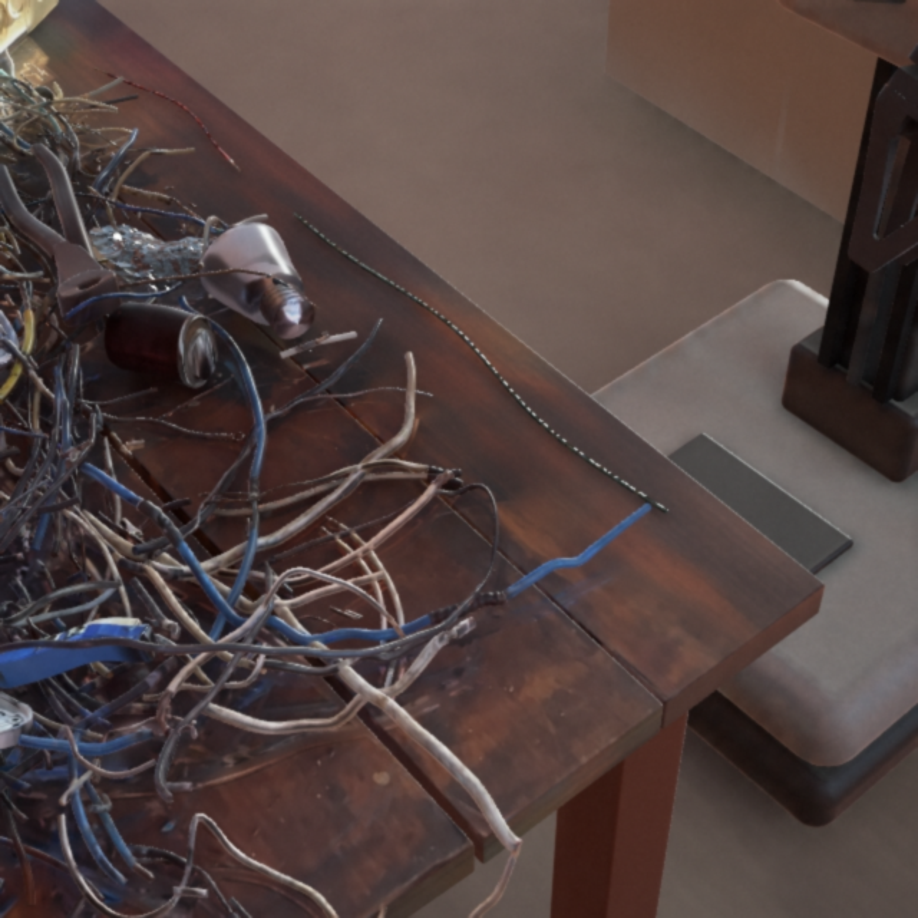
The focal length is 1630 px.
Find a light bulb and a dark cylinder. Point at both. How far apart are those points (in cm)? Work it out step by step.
Light bulb: pixel (241, 290), depth ≈ 90.3 cm
Dark cylinder: pixel (138, 324), depth ≈ 88.2 cm
Gap across the image ≈ 5.7 cm
Depth gap = 90.3 - 88.2 = 2.1 cm
Total distance = sqrt(gap across the image^2 + depth gap^2) = sqrt(5.7^2 + 2.1^2) = 6.1 cm
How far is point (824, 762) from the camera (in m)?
1.454
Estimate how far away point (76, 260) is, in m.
0.911
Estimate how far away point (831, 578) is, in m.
1.530
